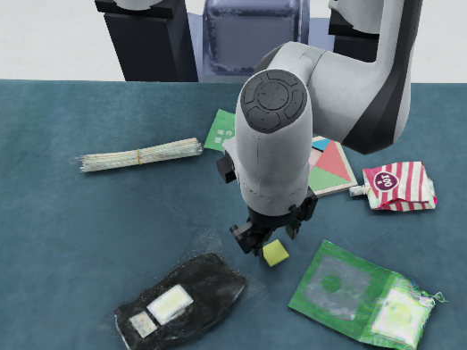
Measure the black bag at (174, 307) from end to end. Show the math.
Actual span ~ 21.5 cm
Edge pixels: (123, 348), (233, 261)
Span in the image = sqrt((233 - 123)**2 + (348 - 261)**2) = 140 px
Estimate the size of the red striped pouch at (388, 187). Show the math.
Actual span ~ 12.6 cm
Edge pixels: (362, 190), (432, 184)
Span in the image = sqrt((432 - 362)**2 + (190 - 184)**2) = 70 px
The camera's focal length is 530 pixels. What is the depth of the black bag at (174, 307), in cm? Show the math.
Distance = focal length * actual span / span in the image = 530 * 21.5 / 140 = 81.4 cm
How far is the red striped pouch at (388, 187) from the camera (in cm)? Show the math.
Distance = focal length * actual span / span in the image = 530 * 12.6 / 70 = 95.4 cm
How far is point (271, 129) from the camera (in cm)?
53.4
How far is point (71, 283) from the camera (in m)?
0.85
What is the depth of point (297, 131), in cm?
54.0
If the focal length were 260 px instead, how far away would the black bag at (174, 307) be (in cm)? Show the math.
Distance = focal length * actual span / span in the image = 260 * 21.5 / 140 = 39.9 cm
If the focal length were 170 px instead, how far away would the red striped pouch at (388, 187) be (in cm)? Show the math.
Distance = focal length * actual span / span in the image = 170 * 12.6 / 70 = 30.6 cm
